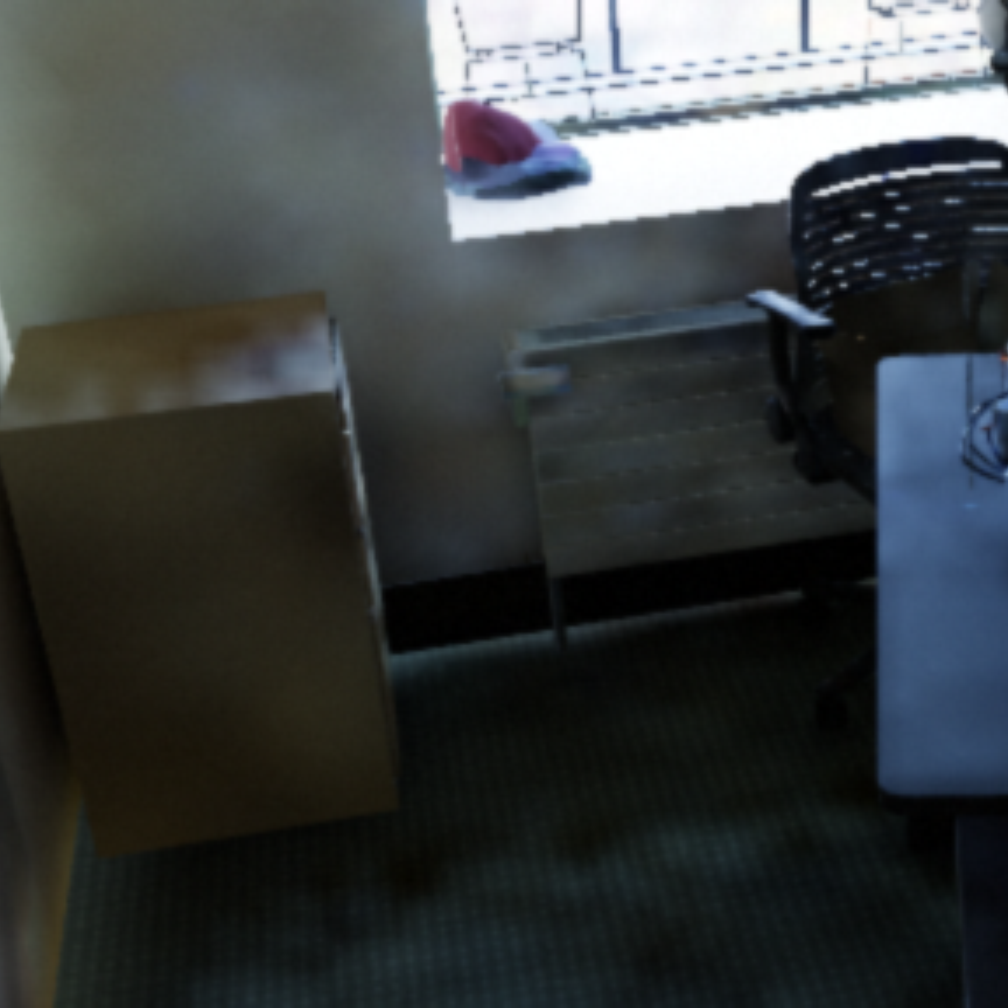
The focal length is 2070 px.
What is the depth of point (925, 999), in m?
2.871
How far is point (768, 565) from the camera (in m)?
3.863
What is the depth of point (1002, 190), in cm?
346.9
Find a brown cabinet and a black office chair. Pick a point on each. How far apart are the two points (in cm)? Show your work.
Brown cabinet: pixel (215, 719), depth ≈ 320.4 cm
Black office chair: pixel (817, 453), depth ≈ 339.1 cm
Offset in the image plane ≈ 102.9 cm
Depth offset = 339.1 − 320.4 = 18.7 cm
Total distance = √(offset in the image plane² + depth offset²) = √(102.9² + 18.7²) = 104.6 cm
